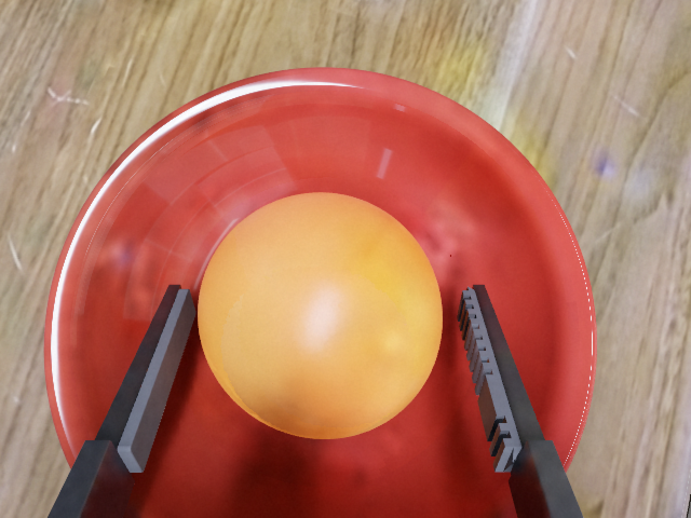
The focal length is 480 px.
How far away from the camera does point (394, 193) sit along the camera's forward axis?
7.32 inches

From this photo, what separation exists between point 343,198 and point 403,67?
4.17 inches

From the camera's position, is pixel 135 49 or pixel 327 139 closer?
pixel 327 139

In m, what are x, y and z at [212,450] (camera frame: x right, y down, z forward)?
(-0.046, 0.067, 0.167)

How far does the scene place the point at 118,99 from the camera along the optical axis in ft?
0.70

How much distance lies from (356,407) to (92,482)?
0.06 metres

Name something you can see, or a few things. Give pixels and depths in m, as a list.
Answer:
- orange ball (296, 352): 0.118 m

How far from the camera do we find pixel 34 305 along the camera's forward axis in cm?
19.7

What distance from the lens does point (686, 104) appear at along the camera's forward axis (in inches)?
8.45

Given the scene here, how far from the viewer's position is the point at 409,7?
0.731ft

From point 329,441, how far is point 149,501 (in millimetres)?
64

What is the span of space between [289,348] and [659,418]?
16.2 centimetres

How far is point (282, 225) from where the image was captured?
128 mm

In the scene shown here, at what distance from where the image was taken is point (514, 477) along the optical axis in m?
0.11

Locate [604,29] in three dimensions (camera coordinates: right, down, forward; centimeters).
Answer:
(11.9, -10.6, 22.1)

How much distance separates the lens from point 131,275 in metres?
0.16

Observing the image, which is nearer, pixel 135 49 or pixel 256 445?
pixel 256 445

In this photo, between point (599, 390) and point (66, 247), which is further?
point (599, 390)
